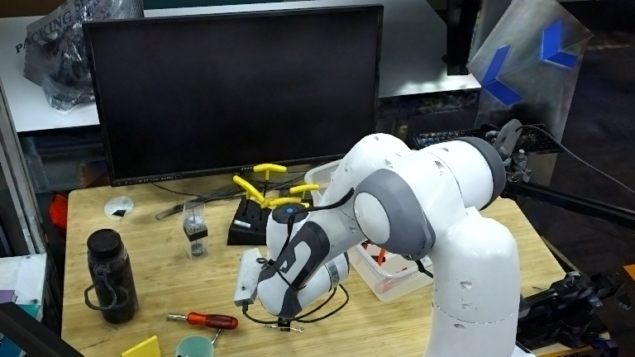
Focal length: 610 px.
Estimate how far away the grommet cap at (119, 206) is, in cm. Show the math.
Real size ≈ 7.6 cm
Endpoints: (105, 204), (133, 208)
Size in the image = sqrt((133 - 105)^2 + (208 - 204)^2) = 28 px
Depth = focal length * real size / size in the image = 610 * 7.6 / 28 = 165.6 cm
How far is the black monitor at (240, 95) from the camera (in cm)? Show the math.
Real size ≈ 72.1 cm
Endpoints: (96, 104), (379, 87)
Size in the image = sqrt((379 - 96)^2 + (104 - 87)^2) = 284 px
Depth = focal length * real size / size in the image = 610 * 72.1 / 284 = 154.9 cm
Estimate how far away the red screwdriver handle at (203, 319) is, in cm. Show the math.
Real size ≈ 16.5 cm
Endpoints: (167, 314), (238, 324)
Size in the image = sqrt((238 - 167)^2 + (324 - 314)^2) = 72 px
Depth = focal length * real size / size in the image = 610 * 16.5 / 72 = 139.8 cm
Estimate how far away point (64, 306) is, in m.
1.393
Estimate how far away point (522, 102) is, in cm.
213.5
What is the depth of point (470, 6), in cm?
200.5
